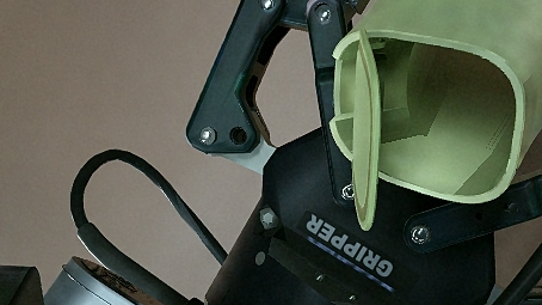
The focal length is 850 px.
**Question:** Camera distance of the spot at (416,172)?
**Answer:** 212 mm

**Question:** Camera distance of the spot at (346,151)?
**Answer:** 216 mm

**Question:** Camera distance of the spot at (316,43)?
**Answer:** 272 mm

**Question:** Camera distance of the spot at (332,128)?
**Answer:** 217 mm

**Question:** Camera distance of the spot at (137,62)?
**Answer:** 515 mm

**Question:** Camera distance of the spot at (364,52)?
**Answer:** 182 mm

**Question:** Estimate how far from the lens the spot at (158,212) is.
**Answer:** 554 mm

